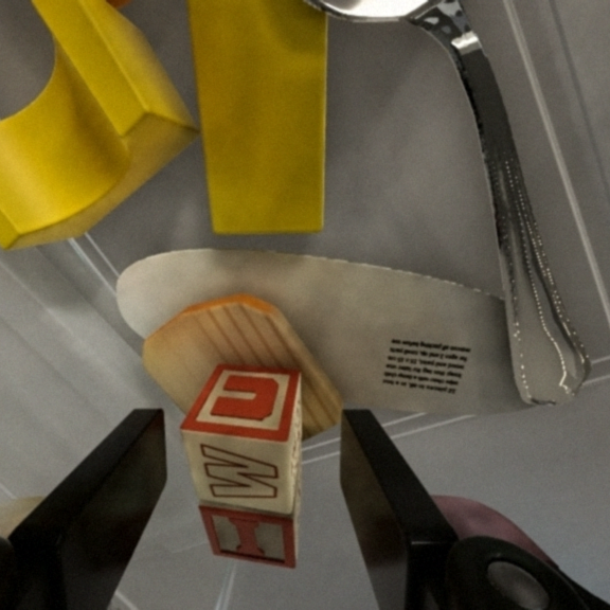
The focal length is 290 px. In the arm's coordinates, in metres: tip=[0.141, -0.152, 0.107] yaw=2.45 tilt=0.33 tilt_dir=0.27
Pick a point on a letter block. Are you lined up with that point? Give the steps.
Letter block: at (235, 536)
Spot straight below the gripper: (272, 379)
Offset right in the image: about -0.008 m
Offset up in the image: about -0.044 m
Image right, in the arm's axes = (cos(yaw), sin(yaw)) = (cos(2.45), sin(2.45)) = (-0.770, 0.638)
Image up, in the arm's axes = (-sin(yaw), cos(yaw)) = (-0.638, -0.770)
Move = offset right * image right + offset up * image up = -0.008 * (-0.770, 0.638) + (-0.044) * (-0.638, -0.770) = (0.034, 0.029) m
Target = tip + move = (0.141, -0.152) + (0.034, 0.029) = (0.175, -0.123) m
Length of the move = sqrt(0.034^2 + 0.029^2) = 0.045 m
Lined up (within 0.02 m)? 0.045 >= 0.02, so no
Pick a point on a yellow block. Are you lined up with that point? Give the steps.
Yellow block: at (47, 161)
Spot straight below the gripper: (272, 379)
Offset right in the image: about -0.065 m
Offset up in the image: about 0.071 m
Image right, in the arm's axes = (cos(yaw), sin(yaw)) = (cos(2.45), sin(2.45)) = (-0.770, 0.638)
Image up, in the arm's axes = (-sin(yaw), cos(yaw)) = (-0.638, -0.770)
Move = offset right * image right + offset up * image up = -0.065 * (-0.770, 0.638) + 0.071 * (-0.638, -0.770) = (0.005, -0.096) m
Target = tip + move = (0.141, -0.152) + (0.005, -0.096) = (0.146, -0.248) m
Length of the move = sqrt(0.005^2 + (-0.096)^2) = 0.096 m
Lined up (within 0.02 m)? 0.096 >= 0.02, so no
